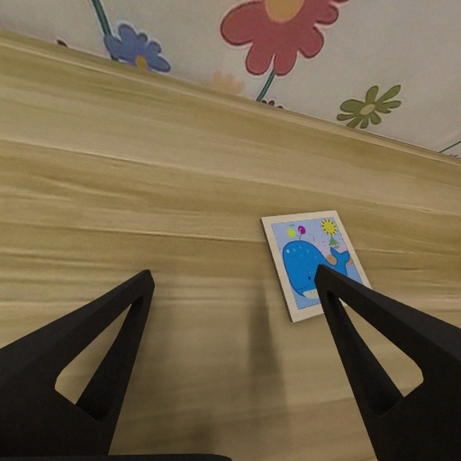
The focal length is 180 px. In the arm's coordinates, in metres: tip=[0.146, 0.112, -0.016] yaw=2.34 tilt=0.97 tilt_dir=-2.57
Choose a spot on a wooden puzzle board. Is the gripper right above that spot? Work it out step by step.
Wooden puzzle board: pixel (284, 285)
Going straight down, the gripper lands at: (214, 286)
Gap right in the image ≈ 0.068 m
Gap up in the image ≈ 0.000 m
Image right, in the arm's axes = (cos(yaw), sin(yaw)) = (cos(2.34), sin(2.34)) = (-0.696, 0.718)
Image up, in the arm's axes = (-sin(yaw), cos(yaw)) = (-0.718, -0.696)
Move = gap right × image right + gap up × image up = 0.068 × (-0.696, 0.718) + 0.000 × (-0.718, -0.696) = (-0.047, 0.049) m
Target = tip + move = (0.146, 0.112) + (-0.047, 0.049) = (0.099, 0.161) m
Distance to move = √((-0.047)² + 0.049²) = 0.068 m
Lined up (within 0.02 m)? 0.068 ≥ 0.02, so no
